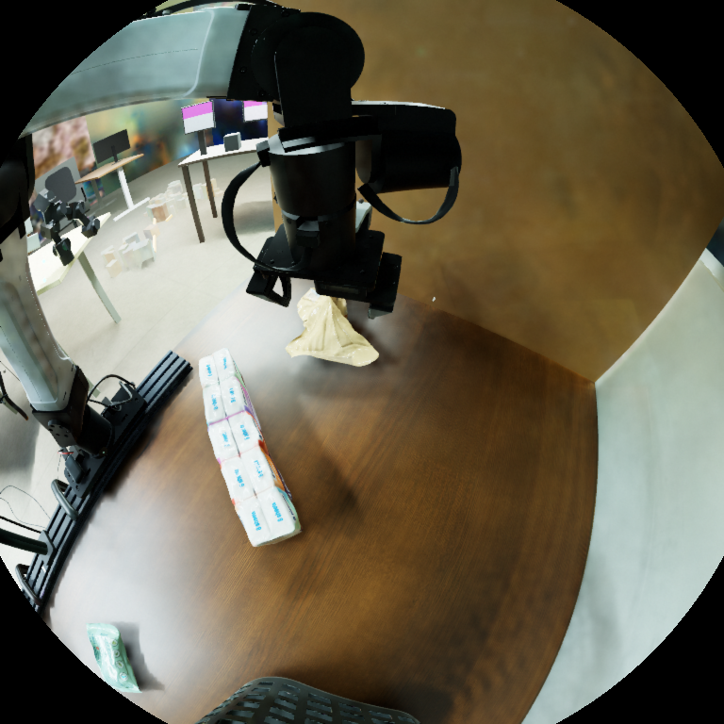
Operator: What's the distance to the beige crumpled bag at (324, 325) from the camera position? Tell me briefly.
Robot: About 440 mm.
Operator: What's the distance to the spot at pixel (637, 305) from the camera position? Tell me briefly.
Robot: About 328 mm.
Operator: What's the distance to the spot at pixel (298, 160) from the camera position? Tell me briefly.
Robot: About 128 mm.
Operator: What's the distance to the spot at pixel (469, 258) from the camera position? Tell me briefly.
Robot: About 453 mm.
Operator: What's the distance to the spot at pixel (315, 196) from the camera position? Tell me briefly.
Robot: About 153 mm.
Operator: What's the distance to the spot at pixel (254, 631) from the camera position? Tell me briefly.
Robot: About 215 mm.
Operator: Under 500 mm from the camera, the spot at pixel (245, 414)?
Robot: yes
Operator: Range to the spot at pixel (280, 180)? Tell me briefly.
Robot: Maybe 145 mm.
